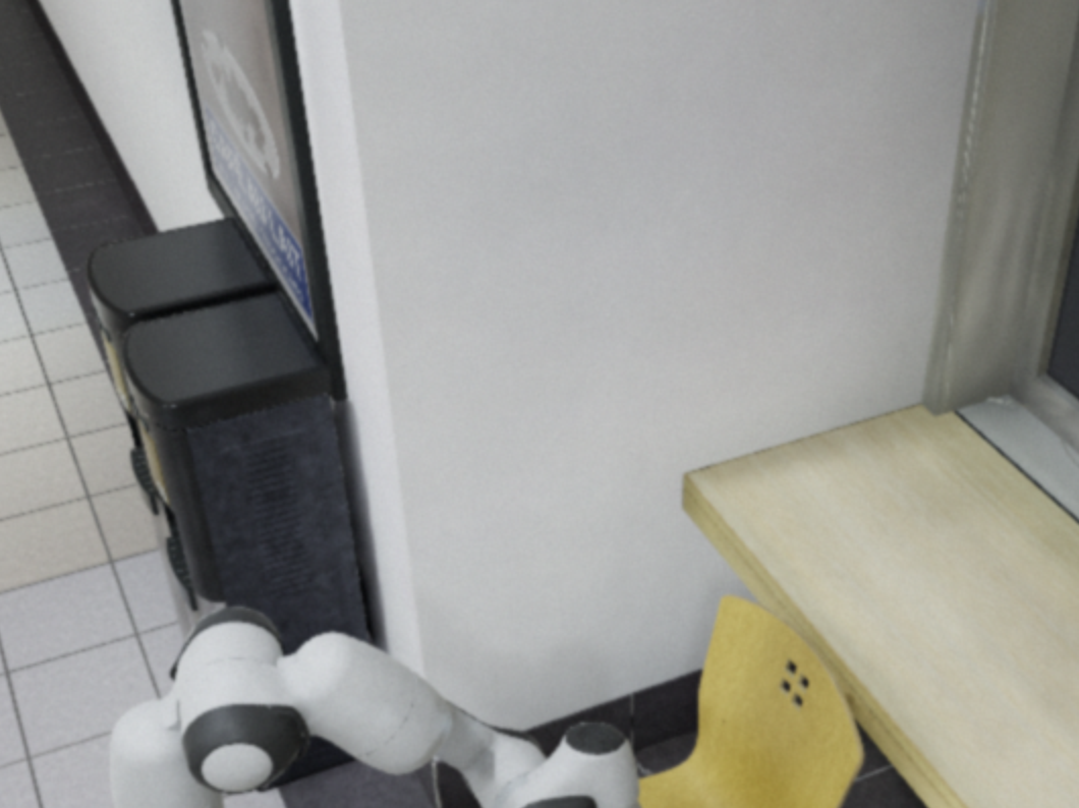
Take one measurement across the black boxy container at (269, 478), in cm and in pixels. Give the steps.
True span ≈ 33.3 cm
Endpoints: (163, 503), (339, 462)
Span in the image = √((339 - 163)² + (503 - 462)²) = 181 px
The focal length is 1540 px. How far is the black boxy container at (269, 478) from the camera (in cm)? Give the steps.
Depth = focal length · true span / span in the image = 1540 · 33.3 / 181 = 283.3 cm
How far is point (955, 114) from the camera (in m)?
2.77
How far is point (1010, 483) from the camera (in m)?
2.98
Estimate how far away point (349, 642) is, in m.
1.59
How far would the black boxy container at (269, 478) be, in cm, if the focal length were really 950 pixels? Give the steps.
Depth = focal length · true span / span in the image = 950 · 33.3 / 181 = 174.8 cm
